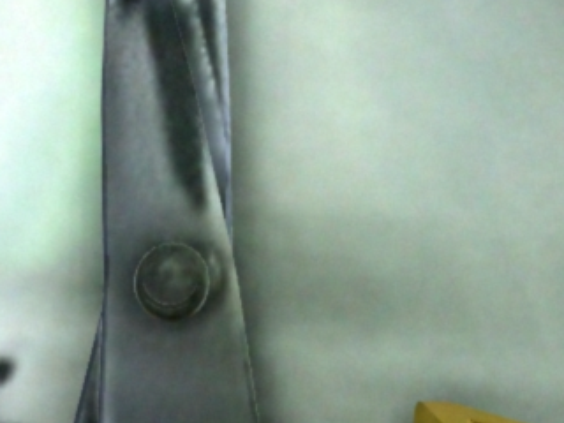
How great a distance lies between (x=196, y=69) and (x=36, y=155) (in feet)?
0.130

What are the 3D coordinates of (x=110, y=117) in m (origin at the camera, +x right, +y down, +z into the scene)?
(-0.034, -0.019, 0.099)

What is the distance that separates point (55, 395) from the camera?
93 mm

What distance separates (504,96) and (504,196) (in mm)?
26

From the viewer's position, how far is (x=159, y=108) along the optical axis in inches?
3.97

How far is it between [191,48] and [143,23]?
12 mm

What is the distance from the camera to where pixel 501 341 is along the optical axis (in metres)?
0.106

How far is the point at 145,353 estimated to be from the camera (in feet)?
0.280

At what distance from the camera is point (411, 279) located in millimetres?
108

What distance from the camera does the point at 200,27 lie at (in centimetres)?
11.4

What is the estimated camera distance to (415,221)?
0.112 m

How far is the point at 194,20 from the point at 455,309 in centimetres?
8.0

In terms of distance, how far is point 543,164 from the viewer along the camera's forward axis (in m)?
0.121

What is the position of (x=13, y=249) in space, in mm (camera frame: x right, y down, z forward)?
(-53, 7, 100)

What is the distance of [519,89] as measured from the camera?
0.420 feet

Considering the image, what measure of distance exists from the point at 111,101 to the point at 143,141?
1.2 cm

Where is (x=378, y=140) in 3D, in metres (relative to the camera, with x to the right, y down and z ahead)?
(0.021, -0.017, 0.118)
